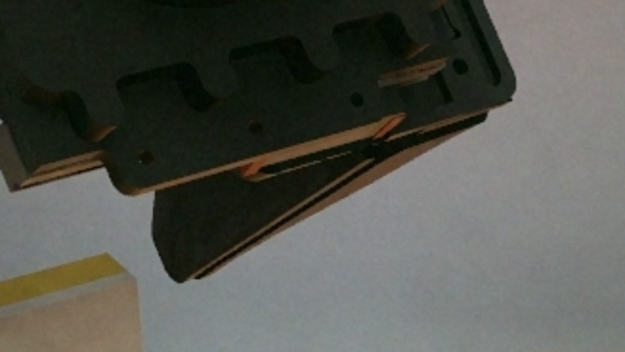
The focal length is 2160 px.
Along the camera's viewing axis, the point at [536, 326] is 60 centimetres out.
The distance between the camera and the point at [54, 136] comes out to 30 centimetres.
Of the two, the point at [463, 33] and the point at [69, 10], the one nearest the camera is the point at [69, 10].
